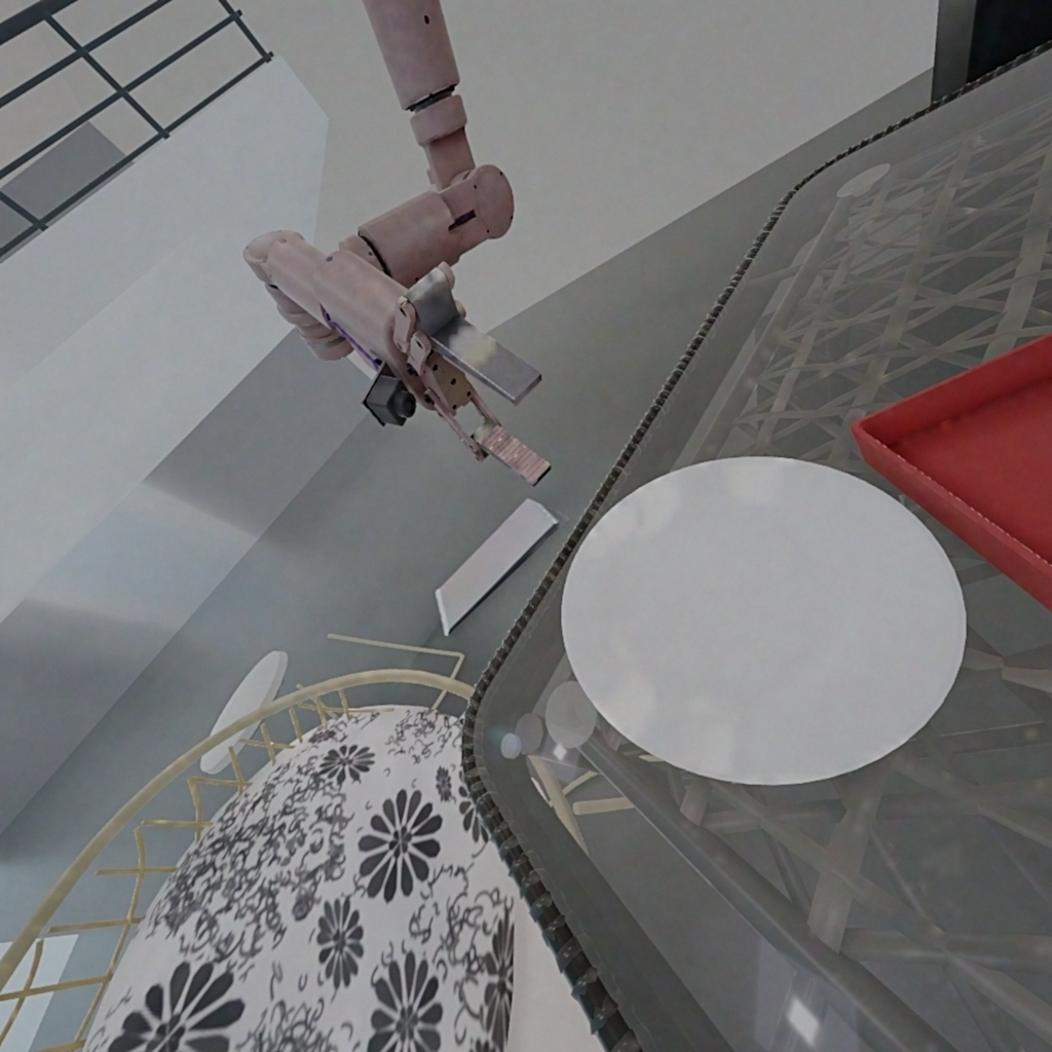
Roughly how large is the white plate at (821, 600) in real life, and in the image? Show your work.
Actual size ~ 14.3 cm
Opposite edges: (763, 457), (763, 783)
Apparent size = 783 - 457 = 326 px
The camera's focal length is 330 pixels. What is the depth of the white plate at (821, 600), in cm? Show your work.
Depth = focal length * actual size / apparent size = 330 * 14.3 / 326 = 14.5 cm
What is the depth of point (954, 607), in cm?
10.2
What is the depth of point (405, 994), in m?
0.312
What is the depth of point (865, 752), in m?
0.097
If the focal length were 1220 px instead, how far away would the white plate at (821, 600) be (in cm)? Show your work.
Depth = focal length * actual size / apparent size = 1220 * 14.3 / 326 = 53.5 cm
